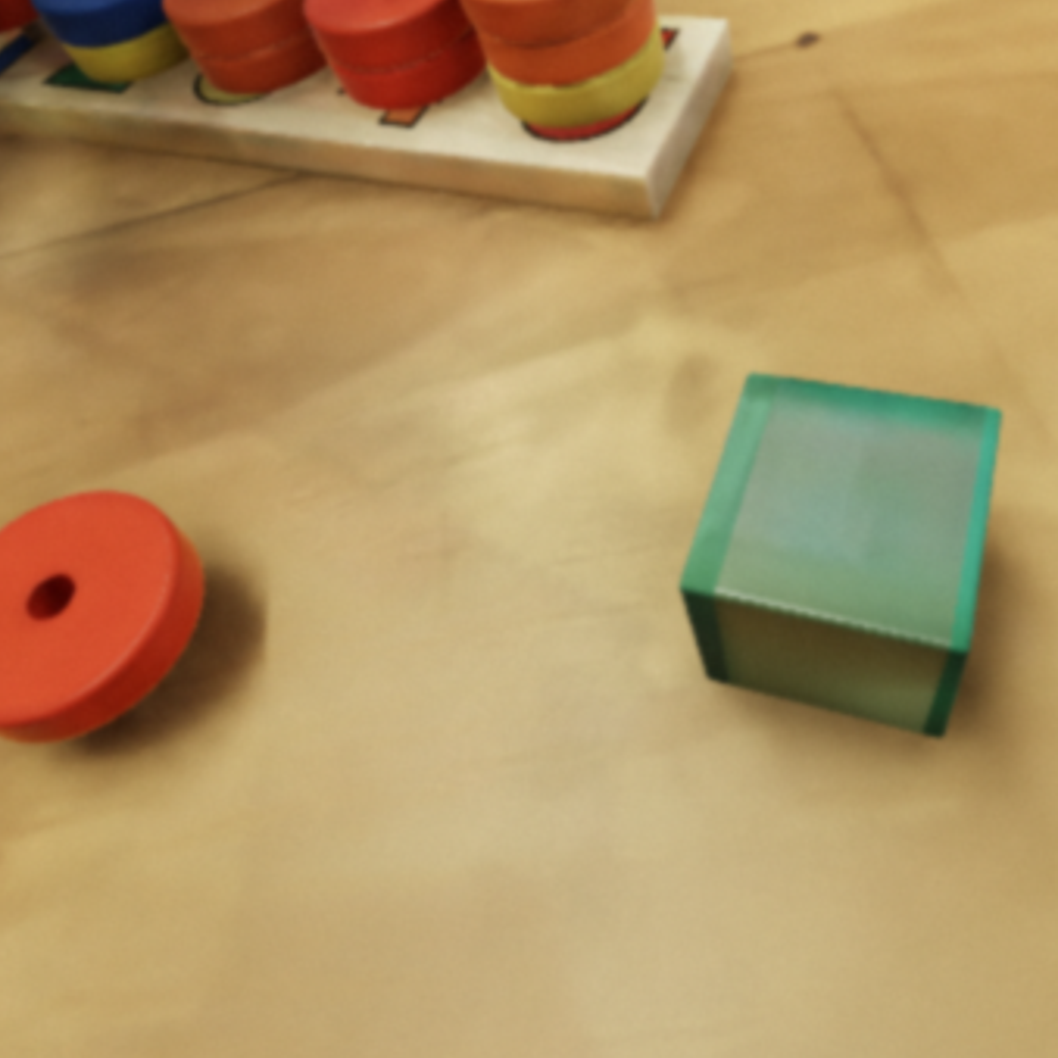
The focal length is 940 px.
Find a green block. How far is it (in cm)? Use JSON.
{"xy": [875, 538], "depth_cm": 10.7}
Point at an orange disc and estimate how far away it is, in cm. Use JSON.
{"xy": [541, 7], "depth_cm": 16.7}
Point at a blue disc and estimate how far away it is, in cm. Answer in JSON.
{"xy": [82, 17], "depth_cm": 21.5}
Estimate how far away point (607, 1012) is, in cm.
11.0
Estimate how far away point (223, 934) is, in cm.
12.2
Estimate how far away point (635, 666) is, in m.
0.135
